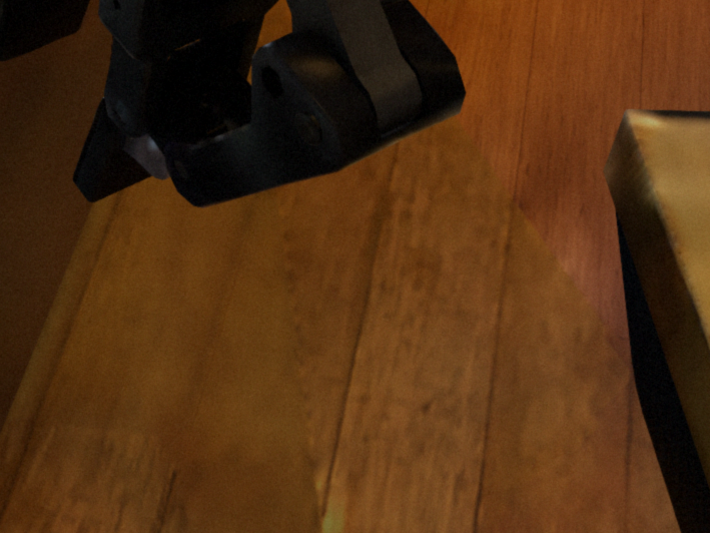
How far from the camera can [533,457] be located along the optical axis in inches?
61.96

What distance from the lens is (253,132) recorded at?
26.5cm

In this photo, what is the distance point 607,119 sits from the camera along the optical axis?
1.955 metres

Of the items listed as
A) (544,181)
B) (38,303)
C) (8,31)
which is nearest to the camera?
(8,31)

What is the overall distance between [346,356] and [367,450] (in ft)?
0.380

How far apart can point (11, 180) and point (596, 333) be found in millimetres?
731

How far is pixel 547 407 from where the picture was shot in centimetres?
162.1

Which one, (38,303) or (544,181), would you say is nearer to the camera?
(38,303)

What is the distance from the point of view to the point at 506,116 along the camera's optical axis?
192.8cm

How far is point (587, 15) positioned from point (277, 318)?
693mm

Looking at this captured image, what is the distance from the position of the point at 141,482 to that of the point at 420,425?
0.902ft

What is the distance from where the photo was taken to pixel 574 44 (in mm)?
2050

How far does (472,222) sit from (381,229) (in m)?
0.104

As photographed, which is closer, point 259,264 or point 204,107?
point 204,107

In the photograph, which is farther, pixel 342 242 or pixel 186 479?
pixel 342 242

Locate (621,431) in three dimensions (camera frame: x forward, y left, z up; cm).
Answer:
(161.5, -25.6, -15.8)

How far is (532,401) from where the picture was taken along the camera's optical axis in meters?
1.623

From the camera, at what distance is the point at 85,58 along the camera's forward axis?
1360mm

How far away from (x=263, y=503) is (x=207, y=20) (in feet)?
4.022

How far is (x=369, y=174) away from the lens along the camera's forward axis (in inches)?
71.57

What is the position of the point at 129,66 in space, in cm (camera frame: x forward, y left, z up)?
(29.1, 4.0, 3.5)

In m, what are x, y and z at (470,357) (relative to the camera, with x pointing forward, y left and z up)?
(1.651, -0.114, -0.090)

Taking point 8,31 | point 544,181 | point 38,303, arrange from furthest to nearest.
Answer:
point 544,181 > point 38,303 > point 8,31
